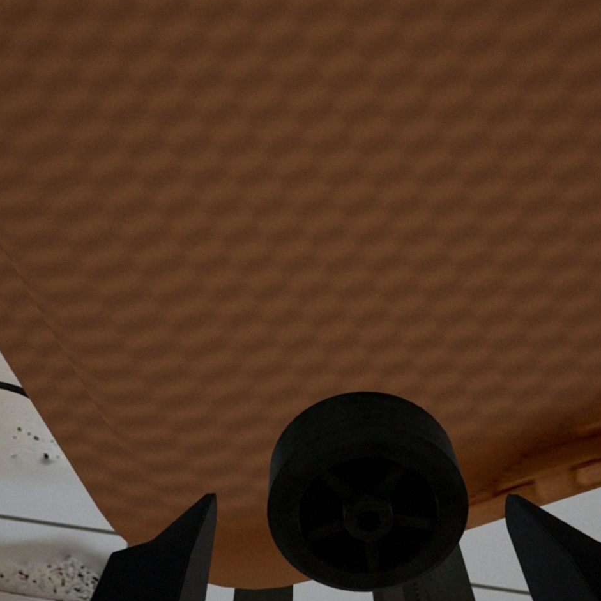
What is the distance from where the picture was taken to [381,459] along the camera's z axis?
151mm

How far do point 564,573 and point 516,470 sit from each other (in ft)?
0.162

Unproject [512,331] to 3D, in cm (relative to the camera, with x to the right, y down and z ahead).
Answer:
(4.4, 0.6, 15.1)

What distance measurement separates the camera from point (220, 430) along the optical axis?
0.160 metres

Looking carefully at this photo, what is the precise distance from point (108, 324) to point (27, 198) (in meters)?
0.030

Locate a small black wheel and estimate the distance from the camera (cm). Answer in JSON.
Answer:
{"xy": [349, 517], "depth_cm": 14.6}

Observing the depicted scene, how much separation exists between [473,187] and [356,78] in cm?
3.0

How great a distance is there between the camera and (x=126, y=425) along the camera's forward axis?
0.160 meters

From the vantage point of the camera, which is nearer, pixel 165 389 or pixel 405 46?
pixel 405 46

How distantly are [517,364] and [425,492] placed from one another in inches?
1.30

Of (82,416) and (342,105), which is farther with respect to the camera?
(82,416)

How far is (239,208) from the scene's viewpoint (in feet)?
0.464

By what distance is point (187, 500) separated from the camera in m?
0.167

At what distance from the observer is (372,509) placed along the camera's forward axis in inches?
5.74

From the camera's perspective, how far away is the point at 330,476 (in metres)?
0.145

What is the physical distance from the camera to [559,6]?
12.7 cm

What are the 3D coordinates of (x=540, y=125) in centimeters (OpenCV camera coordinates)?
(4.4, -3.2, 13.5)
